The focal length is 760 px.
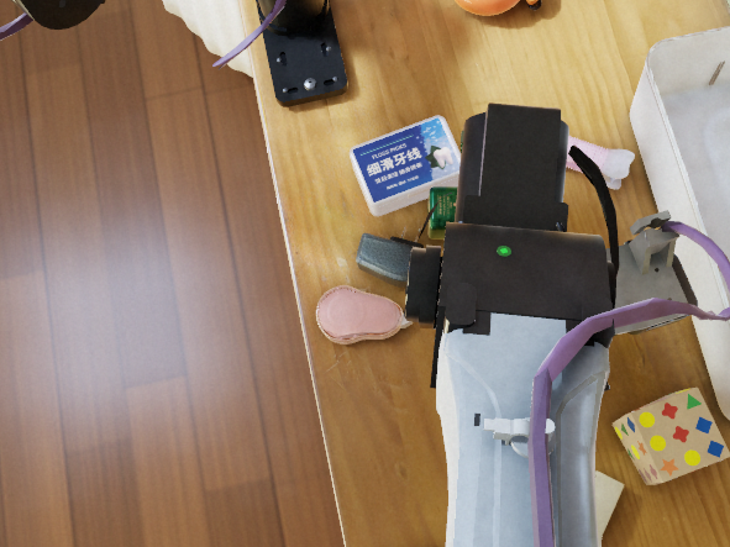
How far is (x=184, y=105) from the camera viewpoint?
1.582 m

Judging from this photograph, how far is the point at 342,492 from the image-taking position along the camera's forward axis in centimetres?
62.7

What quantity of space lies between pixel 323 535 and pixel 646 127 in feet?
3.117

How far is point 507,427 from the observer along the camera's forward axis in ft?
0.809

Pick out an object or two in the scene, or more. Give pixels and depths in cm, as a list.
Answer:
- puzzle cube (677,437): 56.6 cm
- pink correction tape (358,308): 65.2 cm

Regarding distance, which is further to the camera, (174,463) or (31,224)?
(31,224)

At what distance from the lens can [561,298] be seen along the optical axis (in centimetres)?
29.2

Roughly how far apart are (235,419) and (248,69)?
0.658 meters

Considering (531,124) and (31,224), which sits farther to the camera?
(31,224)

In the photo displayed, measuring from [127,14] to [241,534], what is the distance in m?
1.109

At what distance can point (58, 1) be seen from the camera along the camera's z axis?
17.50 inches

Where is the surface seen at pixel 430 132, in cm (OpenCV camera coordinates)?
(5.8, -12.4, 67.3)

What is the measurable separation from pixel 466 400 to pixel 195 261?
4.187 ft

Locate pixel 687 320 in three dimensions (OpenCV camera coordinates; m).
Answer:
(0.276, 0.040, 0.647)

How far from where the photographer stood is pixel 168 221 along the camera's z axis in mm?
1513

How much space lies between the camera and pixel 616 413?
0.629 metres

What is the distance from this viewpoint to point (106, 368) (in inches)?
56.63

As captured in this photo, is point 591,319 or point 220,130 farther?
point 220,130
